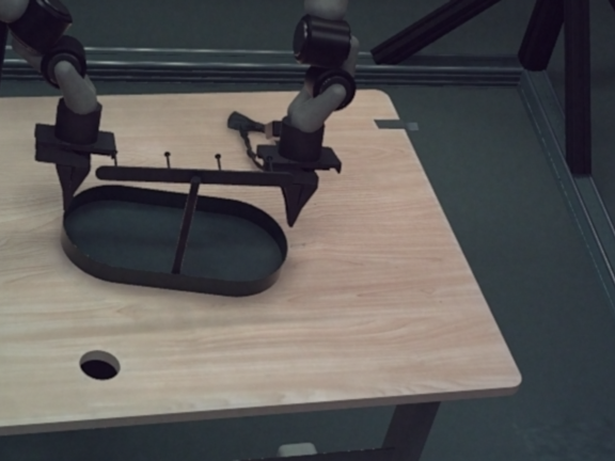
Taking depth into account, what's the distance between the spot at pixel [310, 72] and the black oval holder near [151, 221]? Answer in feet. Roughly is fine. 1 ft or so.
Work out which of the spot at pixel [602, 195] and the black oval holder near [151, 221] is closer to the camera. The black oval holder near [151, 221].
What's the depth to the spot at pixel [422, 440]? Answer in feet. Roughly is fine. I'd say 10 ft.
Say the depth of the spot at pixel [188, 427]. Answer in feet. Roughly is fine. The spot at pixel [188, 427] sits about 12 ft away.
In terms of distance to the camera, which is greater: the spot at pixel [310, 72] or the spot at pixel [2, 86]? My answer is the spot at pixel [2, 86].
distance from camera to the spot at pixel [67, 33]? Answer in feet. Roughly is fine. It's 14 ft away.
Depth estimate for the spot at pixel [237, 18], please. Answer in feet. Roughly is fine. 14 ft, roughly.
